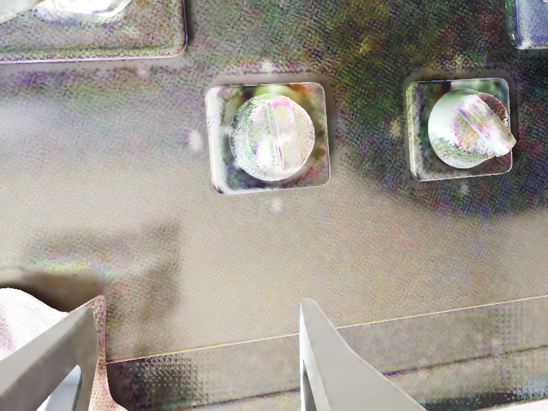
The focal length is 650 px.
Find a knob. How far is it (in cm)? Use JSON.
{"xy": [459, 144], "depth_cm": 28.9}
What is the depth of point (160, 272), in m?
0.275
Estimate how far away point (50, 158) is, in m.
0.261
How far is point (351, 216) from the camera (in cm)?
29.7
